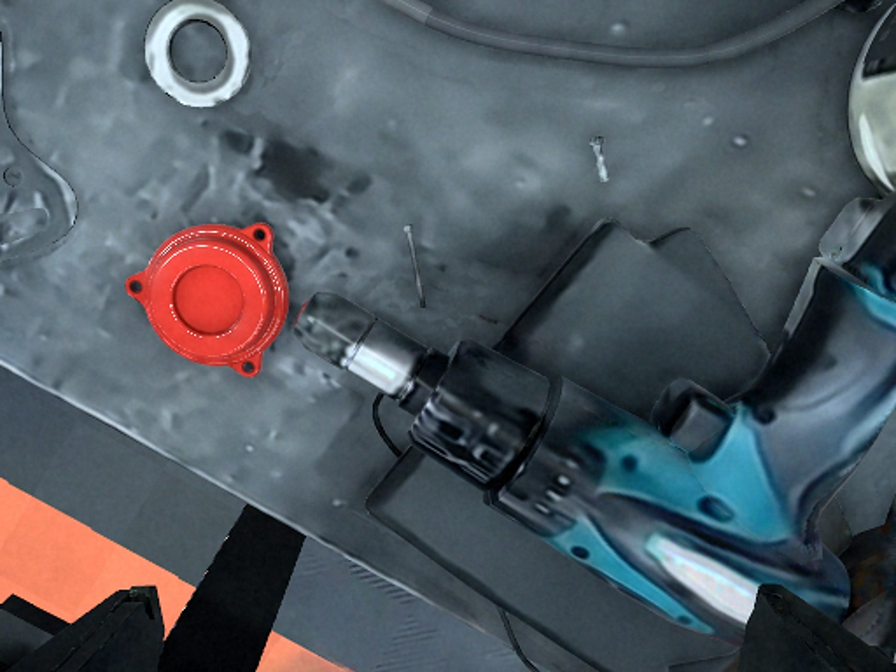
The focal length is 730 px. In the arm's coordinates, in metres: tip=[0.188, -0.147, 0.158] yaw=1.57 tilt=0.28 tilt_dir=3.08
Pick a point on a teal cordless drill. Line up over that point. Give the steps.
Teal cordless drill: pixel (639, 527)
Going straight down, the gripper lands at: (439, 320)
Offset right in the picture ~ 0.074 m
Offset up in the picture ~ -0.066 m
Picture right, in the arm's axes = (cos(yaw), sin(yaw)) = (cos(1.57), sin(1.57)) = (0.001, 1.000)
Picture up, in the arm's axes = (-sin(yaw), cos(yaw)) = (-1.000, 0.001)
Move = offset right * picture right + offset up * picture up = 0.074 * (0.001, 1.000) + (-0.066) * (-1.000, 0.001) = (0.066, 0.074) m
Target = tip + move = (0.188, -0.147) + (0.066, 0.074) = (0.254, -0.073) m
Length of the move = sqrt(0.066**2 + 0.074**2) = 0.099 m
Lined up already (within 0.02 m)? 0.099 >= 0.02, so no
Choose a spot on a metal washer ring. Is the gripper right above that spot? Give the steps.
Metal washer ring: pixel (221, 84)
Going straight down, the gripper lands at: (439, 320)
Offset right in the picture ~ -0.090 m
Offset up in the picture ~ 0.099 m
Picture right, in the arm's axes = (cos(yaw), sin(yaw)) = (cos(1.57), sin(1.57)) = (0.001, 1.000)
Picture up, in the arm's axes = (-sin(yaw), cos(yaw)) = (-1.000, 0.001)
Move = offset right * picture right + offset up * picture up = -0.090 * (0.001, 1.000) + 0.099 * (-1.000, 0.001) = (-0.099, -0.090) m
Target = tip + move = (0.188, -0.147) + (-0.099, -0.090) = (0.089, -0.237) m
Length of the move = sqrt((-0.099)**2 + (-0.090)**2) = 0.134 m
Lined up (within 0.02 m)? 0.134 >= 0.02, so no
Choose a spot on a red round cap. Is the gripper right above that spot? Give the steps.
Red round cap: pixel (233, 296)
Going straight down, the gripper lands at: (439, 320)
Offset right in the picture ~ -0.087 m
Offset up in the picture ~ 0.013 m
Picture right, in the arm's axes = (cos(yaw), sin(yaw)) = (cos(1.57), sin(1.57)) = (0.001, 1.000)
Picture up, in the arm's axes = (-sin(yaw), cos(yaw)) = (-1.000, 0.001)
Move = offset right * picture right + offset up * picture up = -0.087 * (0.001, 1.000) + 0.013 * (-1.000, 0.001) = (-0.013, -0.087) m
Target = tip + move = (0.188, -0.147) + (-0.013, -0.087) = (0.175, -0.234) m
Length of the move = sqrt((-0.013)**2 + (-0.087)**2) = 0.088 m
Lined up (within 0.02 m)? 0.088 >= 0.02, so no
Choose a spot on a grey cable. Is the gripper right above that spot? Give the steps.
Grey cable: pixel (545, 48)
Going straight down, the gripper lands at: (439, 320)
Offset right in the picture ~ 0.042 m
Offset up in the picture ~ 0.114 m
Picture right, in the arm's axes = (cos(yaw), sin(yaw)) = (cos(1.57), sin(1.57)) = (0.001, 1.000)
Picture up, in the arm's axes = (-sin(yaw), cos(yaw)) = (-1.000, 0.001)
Move = offset right * picture right + offset up * picture up = 0.042 * (0.001, 1.000) + 0.114 * (-1.000, 0.001) = (-0.114, 0.042) m
Target = tip + move = (0.188, -0.147) + (-0.114, 0.042) = (0.074, -0.105) m
Length of the move = sqrt((-0.114)**2 + 0.042**2) = 0.121 m
Lined up (within 0.02 m)? 0.121 >= 0.02, so no
